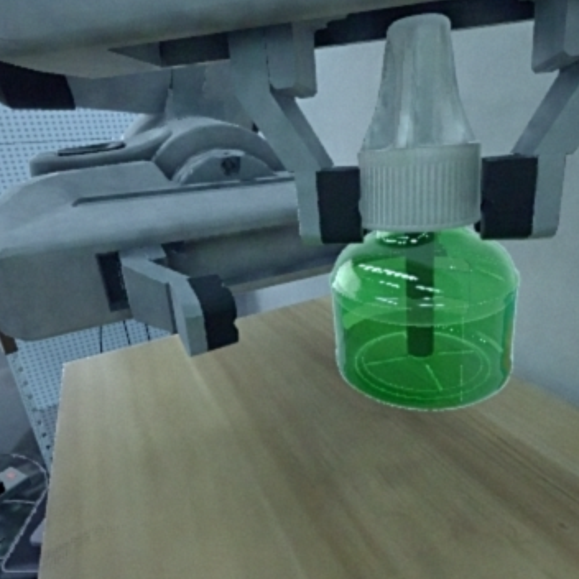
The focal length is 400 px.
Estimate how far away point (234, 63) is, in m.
0.084
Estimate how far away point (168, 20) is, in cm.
7.8
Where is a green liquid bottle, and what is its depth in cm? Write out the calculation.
Pixel: (415, 347)
Edges: (334, 324), (514, 314)
Size in pixels = √((514 − 334)² + (324 − 314)²) = 180 px
Physical size ≈ 4.0 cm
Distance from the camera = focal length × physical size ÷ size in pixels = 400 × 4.0 ÷ 180 = 8.9 cm
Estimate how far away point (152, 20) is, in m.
0.078
